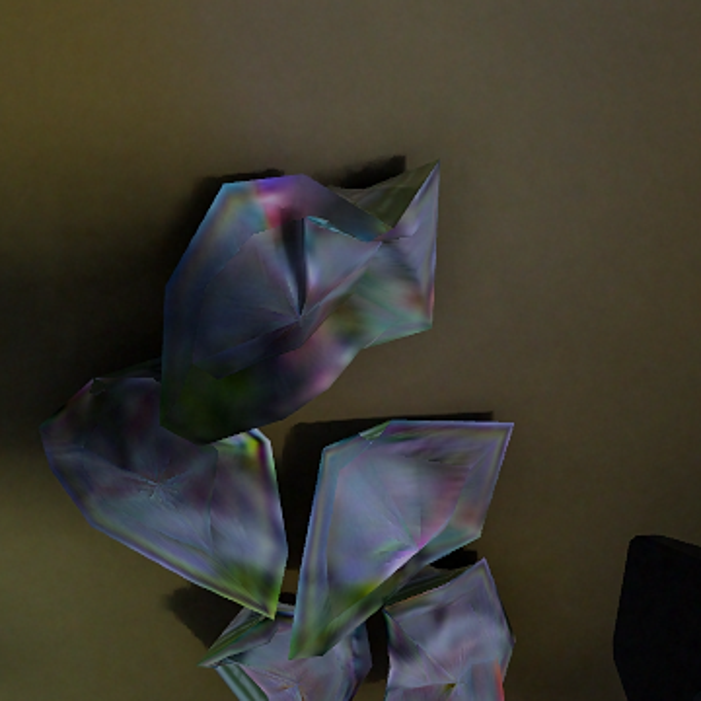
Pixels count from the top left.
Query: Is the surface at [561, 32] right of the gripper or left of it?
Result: right
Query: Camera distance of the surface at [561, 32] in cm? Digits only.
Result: 12.3
